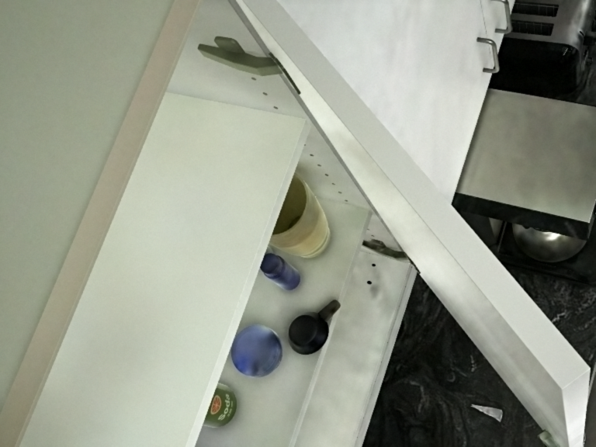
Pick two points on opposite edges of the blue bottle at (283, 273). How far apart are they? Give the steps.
Actual span ≈ 3.2 cm
Edge pixels: (276, 283), (291, 265)
Span in the image = √((291 − 276)² + (283 − 265)²) = 23 px
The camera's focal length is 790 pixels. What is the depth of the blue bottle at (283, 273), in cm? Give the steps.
Distance from the camera = focal length × actual span / span in the image = 790 × 3.2 / 23 = 109.9 cm
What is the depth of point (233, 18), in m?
0.673
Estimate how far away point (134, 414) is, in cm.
79.6
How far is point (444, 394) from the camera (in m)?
1.772
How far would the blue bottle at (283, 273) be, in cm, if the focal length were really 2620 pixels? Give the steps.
Distance from the camera = focal length × actual span / span in the image = 2620 × 3.2 / 23 = 364.5 cm
